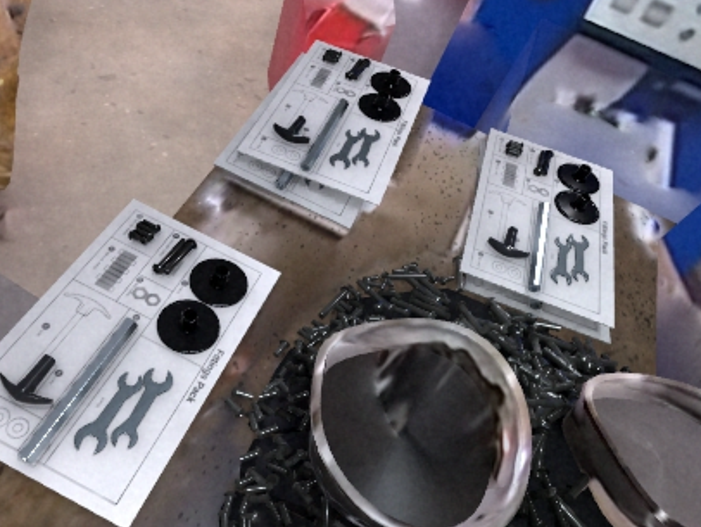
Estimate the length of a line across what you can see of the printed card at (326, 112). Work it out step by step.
Real size ≈ 22.4 cm
Endpoints: (278, 94), (403, 143)
Apparent size = √((403 − 278)² + (143 − 94)²) = 134 px
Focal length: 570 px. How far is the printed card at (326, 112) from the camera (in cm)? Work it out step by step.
Distance = focal length × real size ÷ apparent size = 570 × 22.4 ÷ 134 = 95.3 cm
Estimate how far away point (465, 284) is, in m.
0.838
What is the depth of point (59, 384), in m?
0.620
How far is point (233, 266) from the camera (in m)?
0.757
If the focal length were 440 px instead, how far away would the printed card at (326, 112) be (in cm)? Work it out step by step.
Distance = focal length × real size ÷ apparent size = 440 × 22.4 ÷ 134 = 73.6 cm
